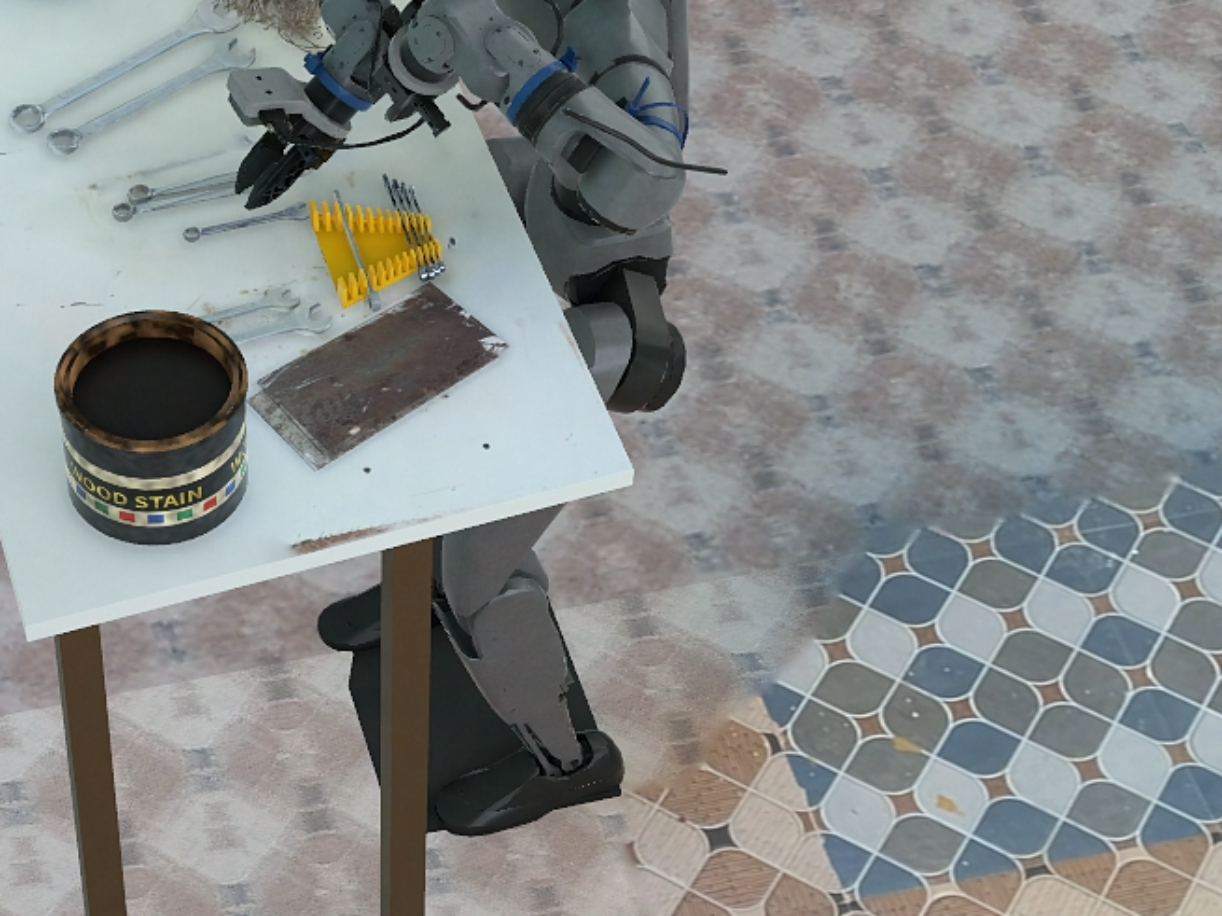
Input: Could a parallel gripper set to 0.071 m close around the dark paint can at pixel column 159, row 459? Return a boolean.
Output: False
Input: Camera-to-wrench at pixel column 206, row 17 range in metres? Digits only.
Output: 3.08
